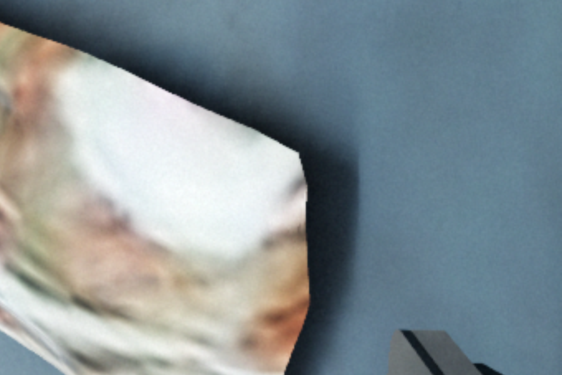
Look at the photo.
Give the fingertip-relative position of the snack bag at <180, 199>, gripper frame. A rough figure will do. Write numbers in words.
Right: two centimetres, up: one centimetre, forward: five centimetres.

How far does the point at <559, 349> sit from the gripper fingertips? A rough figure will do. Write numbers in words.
Eight centimetres.

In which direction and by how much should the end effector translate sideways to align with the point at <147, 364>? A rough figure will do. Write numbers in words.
Right: one centimetre.

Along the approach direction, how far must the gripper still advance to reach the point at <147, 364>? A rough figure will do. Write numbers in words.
Six centimetres.

